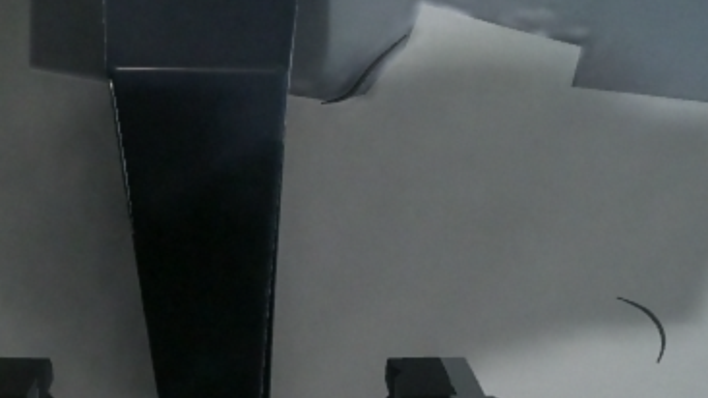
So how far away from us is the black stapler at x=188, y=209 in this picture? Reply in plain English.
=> From where the picture was taken, the black stapler at x=188, y=209 is about 16.4 cm away.
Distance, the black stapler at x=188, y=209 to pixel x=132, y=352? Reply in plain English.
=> A string stretched from the black stapler at x=188, y=209 to pixel x=132, y=352 would measure 11.0 cm.
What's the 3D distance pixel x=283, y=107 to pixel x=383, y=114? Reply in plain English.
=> The distance from pixel x=283, y=107 to pixel x=383, y=114 is 7.4 cm.
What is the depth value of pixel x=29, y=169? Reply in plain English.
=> The z-distance from the camera to pixel x=29, y=169 is 21.8 cm.
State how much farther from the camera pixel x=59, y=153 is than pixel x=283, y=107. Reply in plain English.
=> Along the depth axis, pixel x=59, y=153 lies beyond pixel x=283, y=107 by 6.7 cm.
